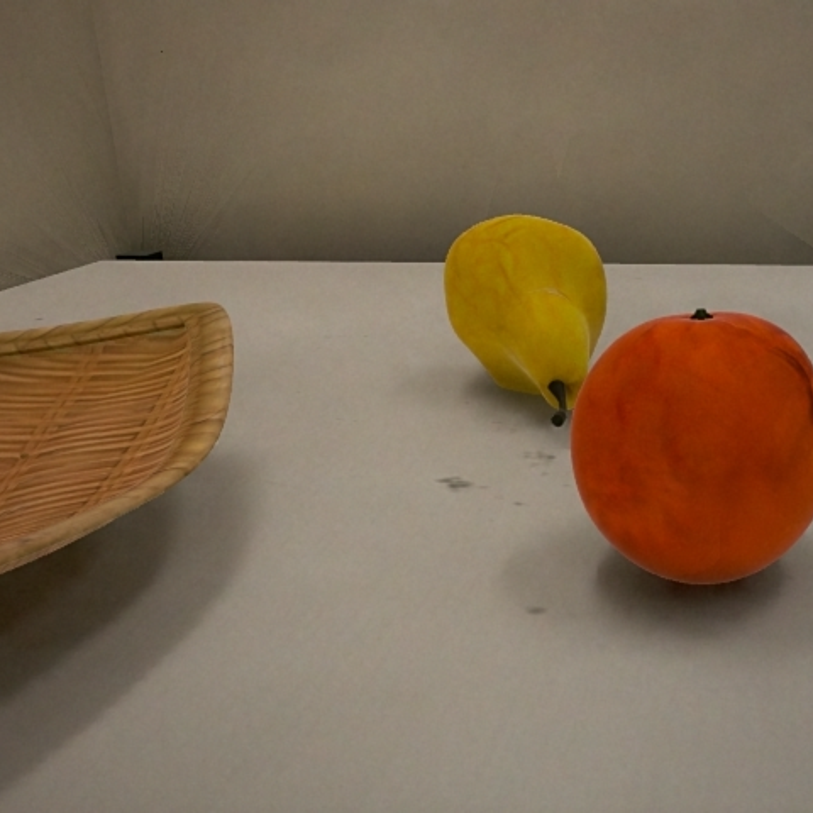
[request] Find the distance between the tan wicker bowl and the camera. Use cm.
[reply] 30.5cm
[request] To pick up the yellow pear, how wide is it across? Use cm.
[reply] 6.6cm
